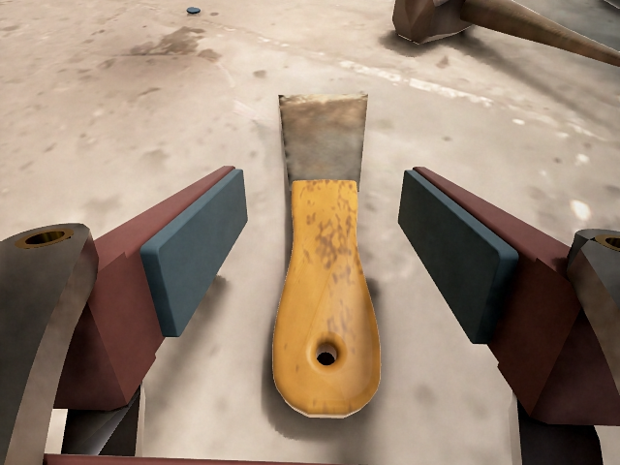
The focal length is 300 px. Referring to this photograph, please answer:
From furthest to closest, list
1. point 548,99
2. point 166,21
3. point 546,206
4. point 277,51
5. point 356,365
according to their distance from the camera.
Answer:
point 166,21
point 277,51
point 548,99
point 546,206
point 356,365

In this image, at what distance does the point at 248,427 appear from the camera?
0.100 m

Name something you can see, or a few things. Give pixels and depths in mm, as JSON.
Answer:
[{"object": "sledgehammer", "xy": [441, 21], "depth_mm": 219}, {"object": "metal scraper", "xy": [326, 159], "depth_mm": 161}]

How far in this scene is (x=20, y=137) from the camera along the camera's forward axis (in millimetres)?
187

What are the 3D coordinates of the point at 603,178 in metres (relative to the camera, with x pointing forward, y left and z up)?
(0.156, -0.154, 0.028)

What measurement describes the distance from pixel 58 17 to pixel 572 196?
43.6 centimetres

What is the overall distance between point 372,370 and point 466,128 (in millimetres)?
157

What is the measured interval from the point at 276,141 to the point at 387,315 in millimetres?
117

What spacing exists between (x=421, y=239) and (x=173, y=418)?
0.101m

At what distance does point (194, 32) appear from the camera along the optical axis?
25.9cm

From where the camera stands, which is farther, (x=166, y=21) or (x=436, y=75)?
(x=166, y=21)

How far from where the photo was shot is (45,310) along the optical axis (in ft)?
0.083

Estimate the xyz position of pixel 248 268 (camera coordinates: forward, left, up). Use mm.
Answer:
(132, 27, -16)

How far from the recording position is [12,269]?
1.24 inches

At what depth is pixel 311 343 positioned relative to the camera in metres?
0.097

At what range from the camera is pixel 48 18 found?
281mm

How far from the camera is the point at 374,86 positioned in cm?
20.7

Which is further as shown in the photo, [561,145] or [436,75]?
[436,75]
